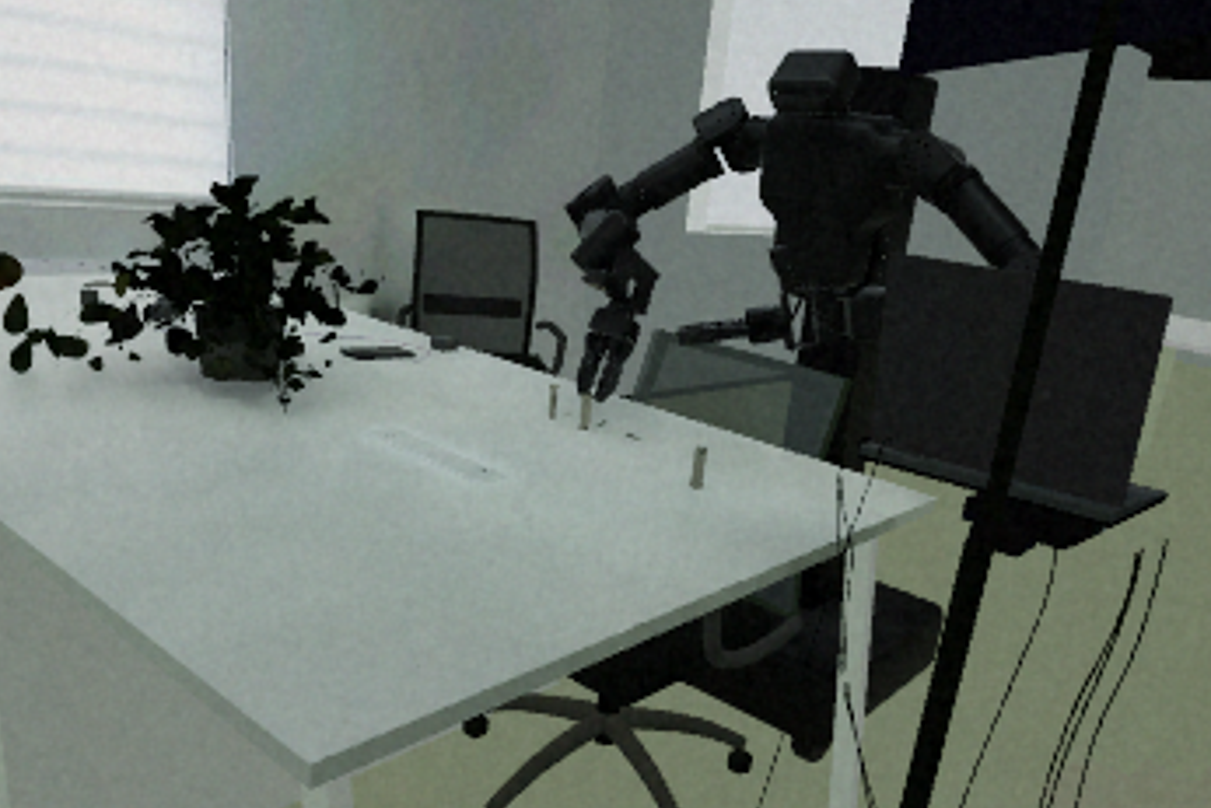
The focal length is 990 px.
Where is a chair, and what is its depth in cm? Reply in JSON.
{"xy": [610, 722], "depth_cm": 195.2}
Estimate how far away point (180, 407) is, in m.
1.653
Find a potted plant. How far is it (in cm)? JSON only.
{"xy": [250, 309], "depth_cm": 176.7}
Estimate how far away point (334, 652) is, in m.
0.964
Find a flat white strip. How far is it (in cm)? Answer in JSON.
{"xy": [460, 466], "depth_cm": 152.7}
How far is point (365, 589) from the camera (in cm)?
110.1
